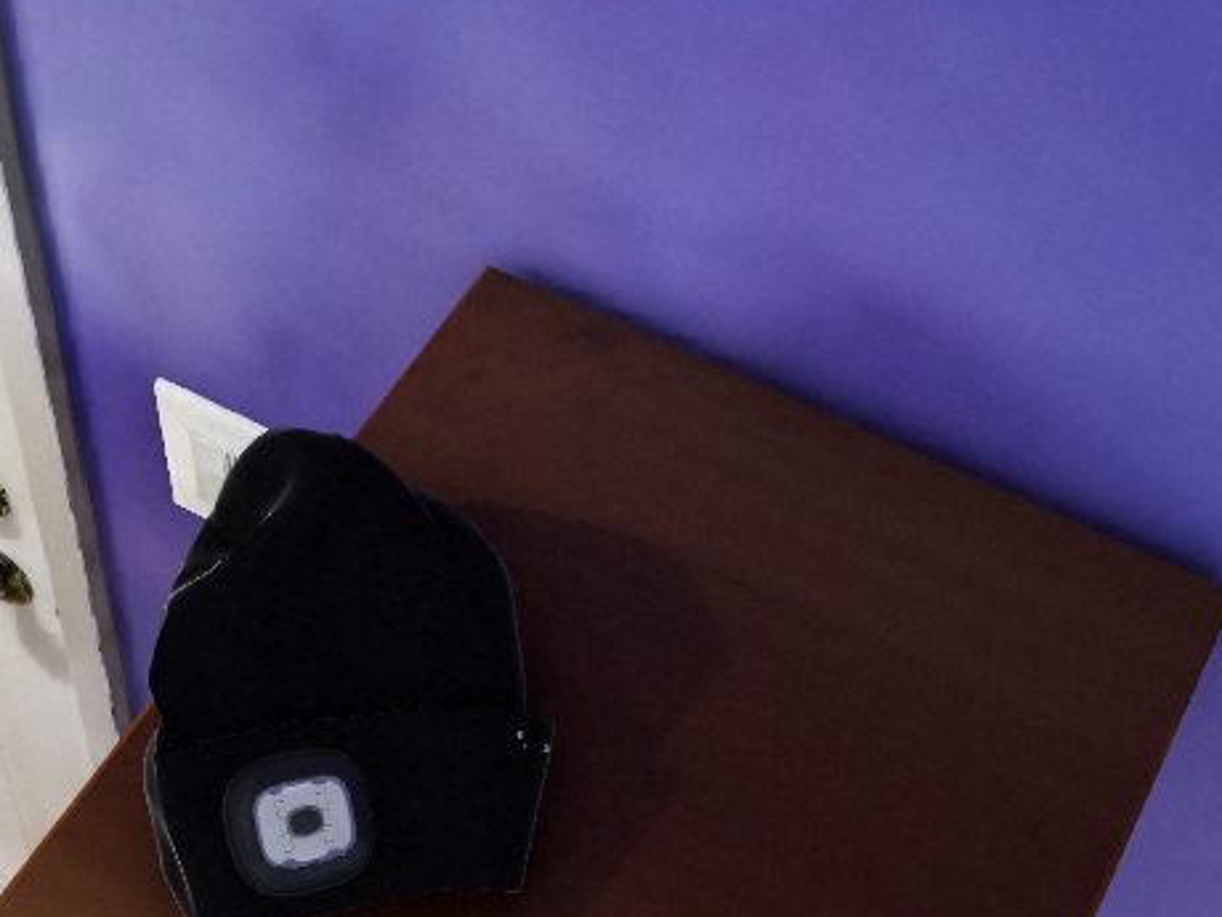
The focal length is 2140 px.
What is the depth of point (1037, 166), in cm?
83.1
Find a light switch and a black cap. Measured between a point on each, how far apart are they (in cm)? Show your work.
Light switch: pixel (184, 415), depth ≈ 129.0 cm
Black cap: pixel (264, 766), depth ≈ 79.0 cm
Gap across the image ≈ 17.7 cm
Depth gap = 129.0 - 79.0 = 50.0 cm
Straight-line distance = √(gap across the image² + depth gap²) = √(17.7² + 50.0²) = 53.0 cm
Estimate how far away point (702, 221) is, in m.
0.95
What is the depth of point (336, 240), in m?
1.10
